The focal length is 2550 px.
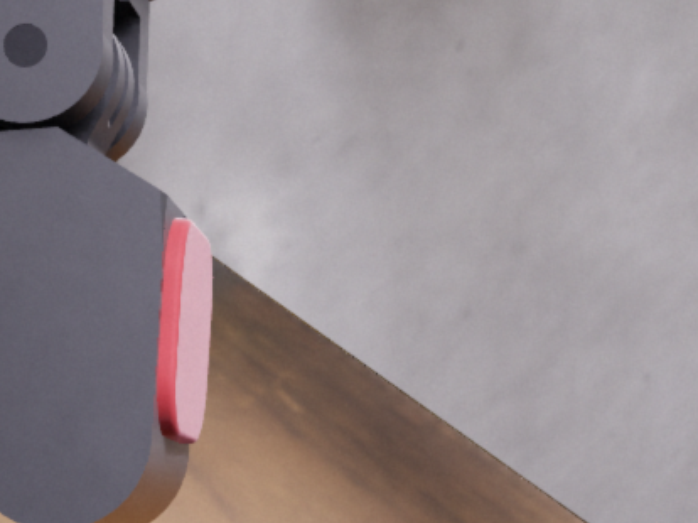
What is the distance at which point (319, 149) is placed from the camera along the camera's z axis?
0.985 meters

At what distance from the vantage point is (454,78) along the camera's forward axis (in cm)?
101.5

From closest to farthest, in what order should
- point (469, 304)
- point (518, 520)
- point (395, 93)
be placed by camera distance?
point (518, 520) < point (395, 93) < point (469, 304)

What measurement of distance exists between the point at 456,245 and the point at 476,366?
0.066 metres

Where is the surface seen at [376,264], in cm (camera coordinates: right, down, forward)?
(1.1, 0.1, 103.0)

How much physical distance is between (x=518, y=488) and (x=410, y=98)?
0.434m

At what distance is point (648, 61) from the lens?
1.083m

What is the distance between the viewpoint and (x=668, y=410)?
3.909ft

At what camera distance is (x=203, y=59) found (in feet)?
3.054

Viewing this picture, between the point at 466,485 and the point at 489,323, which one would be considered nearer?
the point at 466,485

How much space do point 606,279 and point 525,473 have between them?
96 mm

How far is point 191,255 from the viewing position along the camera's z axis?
0.351 m

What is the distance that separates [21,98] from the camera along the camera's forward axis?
1.127 ft

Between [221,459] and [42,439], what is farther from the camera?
[221,459]

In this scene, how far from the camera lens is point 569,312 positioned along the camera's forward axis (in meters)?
1.118

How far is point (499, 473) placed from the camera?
23.29 inches

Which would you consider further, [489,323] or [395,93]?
[489,323]

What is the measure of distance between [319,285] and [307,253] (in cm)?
1.8

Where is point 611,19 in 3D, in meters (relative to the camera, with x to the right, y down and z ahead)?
(0.109, -0.100, 1.057)

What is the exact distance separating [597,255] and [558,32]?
0.118 metres

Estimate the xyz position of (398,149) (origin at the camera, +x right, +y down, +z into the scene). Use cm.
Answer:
(2.0, -4.4, 101.1)

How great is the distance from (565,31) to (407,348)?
0.481 ft

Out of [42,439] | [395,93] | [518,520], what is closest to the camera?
[42,439]
